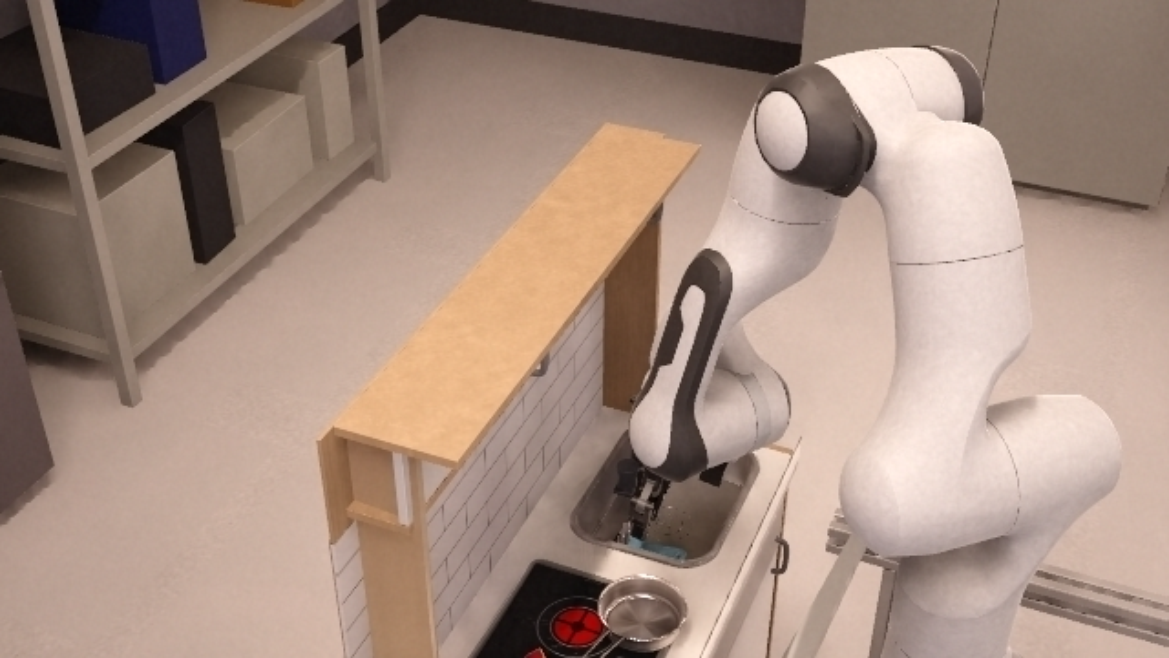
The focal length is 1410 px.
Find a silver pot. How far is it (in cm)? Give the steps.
Position in the image: (652, 613)
Edges: (599, 615), (686, 615)
Size in the image = 686 - 599 = 87 px
Real size ≈ 9.8 cm
Depth = focal length · real size / size in the image = 1410 · 9.8 / 87 = 158.8 cm
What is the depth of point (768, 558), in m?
1.86
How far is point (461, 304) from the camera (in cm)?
136.5
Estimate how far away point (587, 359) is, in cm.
181.1
